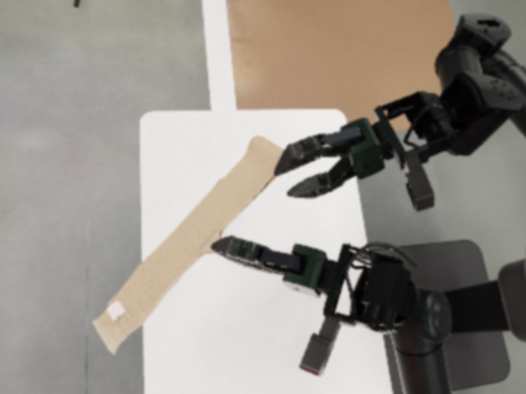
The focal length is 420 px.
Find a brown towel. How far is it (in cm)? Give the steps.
Pixel: (201, 230)
Edge pixels: (103, 340), (278, 146)
Span in pixels = sqrt((278 - 103)**2 + (340 - 146)**2) = 261 px
Physical span ~ 40.0 cm
Depth = focal length * physical span / span in pixels = 420 * 40.0 / 261 = 64.4 cm
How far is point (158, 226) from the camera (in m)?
1.085
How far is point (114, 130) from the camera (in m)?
1.959
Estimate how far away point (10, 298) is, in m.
1.669
